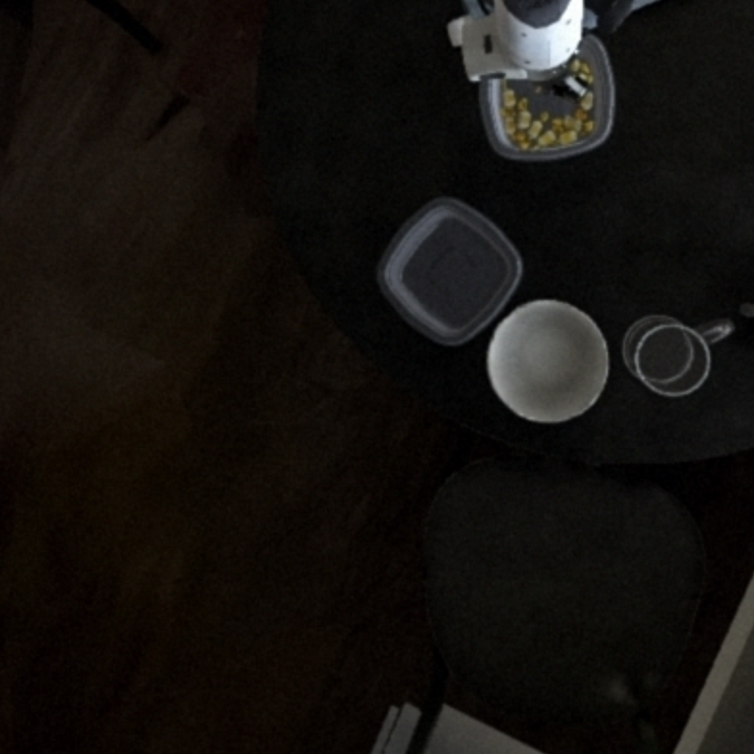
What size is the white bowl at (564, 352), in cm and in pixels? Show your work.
Physical size ≈ 16.4 cm
Edges: (547, 300), (547, 423)
Size in pixels = 423 - 300 = 123 px
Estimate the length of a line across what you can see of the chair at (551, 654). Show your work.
Physical size ≈ 41.7 cm
Edges: (432, 636), (672, 673)
Size in pixels = √((672 - 432)² + (673 - 636)²) = 243 px
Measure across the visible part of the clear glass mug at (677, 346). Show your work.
Physical size ≈ 9.2 cm
Edges: (675, 395), (679, 321)
Size in pixels = √((679 - 675)² + (395 - 321)²) = 74 px
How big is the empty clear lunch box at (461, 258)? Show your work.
Physical size ≈ 18.0 cm
Edges: (403, 317), (496, 225)
Size in pixels = √((496 - 403)² + (317 - 225)²) = 131 px
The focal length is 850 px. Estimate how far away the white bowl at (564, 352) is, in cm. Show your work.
Depth = focal length × physical size / size in pixels = 850 × 16.4 / 123 = 113.3 cm
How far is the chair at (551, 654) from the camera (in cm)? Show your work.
Depth = focal length × physical size / size in pixels = 850 × 41.7 / 243 = 145.9 cm
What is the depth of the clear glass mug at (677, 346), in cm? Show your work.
Depth = focal length × physical size / size in pixels = 850 × 9.2 / 74 = 105.7 cm
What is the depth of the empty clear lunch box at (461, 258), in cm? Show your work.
Depth = focal length × physical size / size in pixels = 850 × 18.0 / 131 = 116.8 cm
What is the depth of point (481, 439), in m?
1.965
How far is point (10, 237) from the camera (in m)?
2.183
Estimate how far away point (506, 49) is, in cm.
91.2
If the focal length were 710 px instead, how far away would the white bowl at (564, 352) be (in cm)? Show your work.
Depth = focal length × physical size / size in pixels = 710 × 16.4 / 123 = 94.7 cm
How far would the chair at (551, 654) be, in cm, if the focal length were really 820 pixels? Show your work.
Depth = focal length × physical size / size in pixels = 820 × 41.7 / 243 = 140.7 cm
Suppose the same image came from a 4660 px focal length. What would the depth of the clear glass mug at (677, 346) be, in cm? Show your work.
Depth = focal length × physical size / size in pixels = 4660 × 9.2 / 74 = 579.4 cm
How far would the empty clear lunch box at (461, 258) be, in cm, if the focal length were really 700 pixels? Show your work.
Depth = focal length × physical size / size in pixels = 700 × 18.0 / 131 = 96.2 cm
